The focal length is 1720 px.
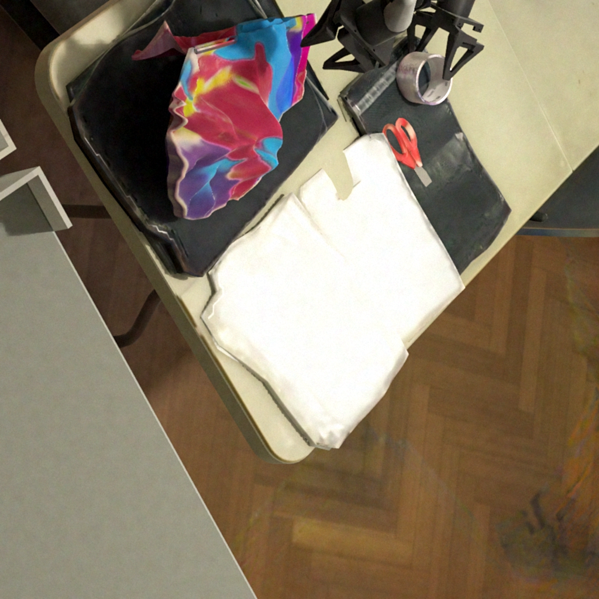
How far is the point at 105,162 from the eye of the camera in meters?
2.383

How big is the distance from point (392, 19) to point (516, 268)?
1870 millimetres

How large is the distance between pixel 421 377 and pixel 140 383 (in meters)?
0.766

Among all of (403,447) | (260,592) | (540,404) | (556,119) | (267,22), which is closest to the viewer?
(267,22)

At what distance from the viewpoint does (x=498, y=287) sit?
158.07 inches

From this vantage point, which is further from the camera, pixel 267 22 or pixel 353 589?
pixel 353 589

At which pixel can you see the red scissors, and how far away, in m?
(413, 154), 2.819 m

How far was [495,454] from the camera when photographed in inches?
156.01

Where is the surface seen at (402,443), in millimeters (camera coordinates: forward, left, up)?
(3772, -226, -314)

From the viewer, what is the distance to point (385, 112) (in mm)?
2782

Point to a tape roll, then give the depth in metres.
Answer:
(411, 62), 2.787 metres

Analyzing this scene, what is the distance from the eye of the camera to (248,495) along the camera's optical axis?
3477mm

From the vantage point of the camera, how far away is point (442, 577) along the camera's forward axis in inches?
150.39

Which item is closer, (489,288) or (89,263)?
(89,263)

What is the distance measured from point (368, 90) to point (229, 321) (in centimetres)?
47.9

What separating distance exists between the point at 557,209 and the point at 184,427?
84.2 cm

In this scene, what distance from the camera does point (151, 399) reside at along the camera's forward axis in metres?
3.338

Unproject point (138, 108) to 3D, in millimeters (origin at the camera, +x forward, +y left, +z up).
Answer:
(2443, 228, 271)

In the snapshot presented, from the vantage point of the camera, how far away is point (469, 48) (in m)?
2.745
